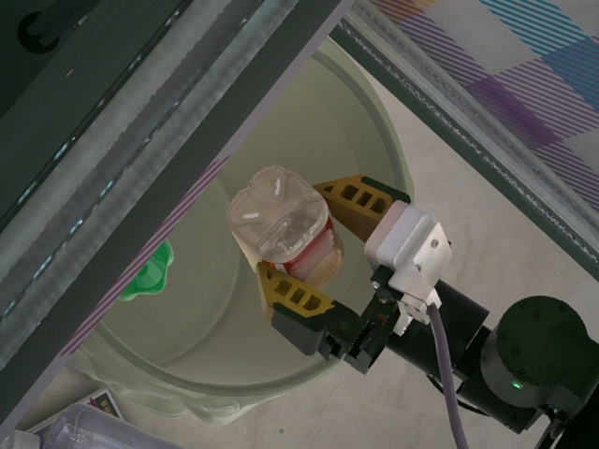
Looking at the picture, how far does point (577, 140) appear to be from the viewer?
1794 millimetres

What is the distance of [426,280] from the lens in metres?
1.244

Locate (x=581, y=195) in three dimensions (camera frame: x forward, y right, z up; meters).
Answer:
(1.879, 0.266, 0.027)

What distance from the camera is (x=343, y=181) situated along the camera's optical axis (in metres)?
1.315

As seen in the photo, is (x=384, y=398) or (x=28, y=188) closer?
(x=28, y=188)

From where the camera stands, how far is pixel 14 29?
2.409 metres

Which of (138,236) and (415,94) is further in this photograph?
(415,94)

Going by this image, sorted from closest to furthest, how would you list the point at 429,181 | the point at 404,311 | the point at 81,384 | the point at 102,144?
1. the point at 102,144
2. the point at 404,311
3. the point at 81,384
4. the point at 429,181

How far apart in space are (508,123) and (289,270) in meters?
0.605

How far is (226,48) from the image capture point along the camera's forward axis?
2.303ft

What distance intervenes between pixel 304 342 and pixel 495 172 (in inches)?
23.51

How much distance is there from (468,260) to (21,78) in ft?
2.756

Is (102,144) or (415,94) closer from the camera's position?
(102,144)

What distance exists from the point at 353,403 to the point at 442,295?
432 mm

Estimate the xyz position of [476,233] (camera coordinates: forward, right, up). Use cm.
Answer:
(175.7, 15.6, -0.8)

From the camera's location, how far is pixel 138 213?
72.6 cm

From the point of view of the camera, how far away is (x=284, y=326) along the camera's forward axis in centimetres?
129.5

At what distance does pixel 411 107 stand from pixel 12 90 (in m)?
0.526

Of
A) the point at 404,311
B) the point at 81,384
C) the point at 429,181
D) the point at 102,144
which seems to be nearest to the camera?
the point at 102,144

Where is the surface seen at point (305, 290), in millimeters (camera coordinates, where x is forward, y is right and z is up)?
(1280, 4, -42)

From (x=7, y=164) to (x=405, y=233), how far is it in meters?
0.256

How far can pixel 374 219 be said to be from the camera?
1.296 metres

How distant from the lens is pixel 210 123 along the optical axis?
74.2cm
